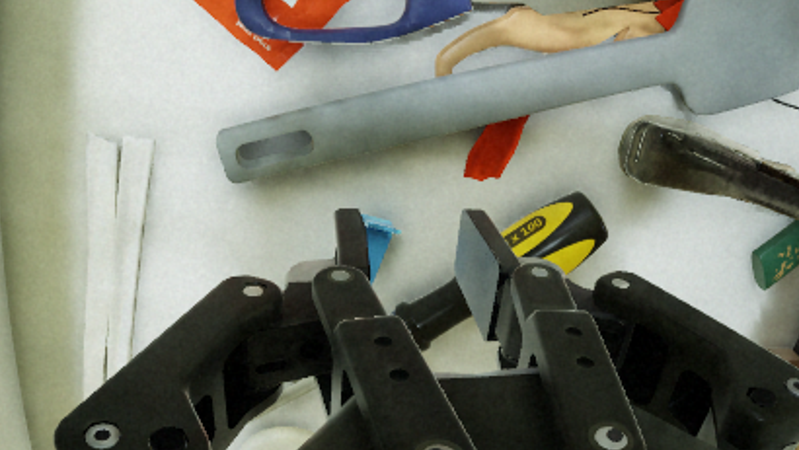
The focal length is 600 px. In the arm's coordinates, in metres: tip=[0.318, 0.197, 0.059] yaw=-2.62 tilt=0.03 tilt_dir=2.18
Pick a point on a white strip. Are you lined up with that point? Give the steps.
White strip: at (141, 174)
Going straight down, the gripper lands at: (381, 166)
Error right in the picture ≈ -0.092 m
Error up in the picture ≈ -0.002 m
Picture right, in the arm's axes = (cos(yaw), sin(yaw)) = (cos(-2.62), sin(-2.62)) = (-0.867, -0.498)
Picture up, in the arm's axes = (-sin(yaw), cos(yaw)) = (0.498, -0.867)
Move = error right × picture right + error up × picture up = -0.092 × (-0.867, -0.498) + (-0.002) × (0.498, -0.867) = (0.079, 0.048) m
Goal = tip + move = (0.318, 0.197) + (0.079, 0.048) = (0.397, 0.245) m
Length of the move = √(0.079² + 0.048²) = 0.092 m
Lined up (within 0.02 m)? 0.092 ≥ 0.02, so no
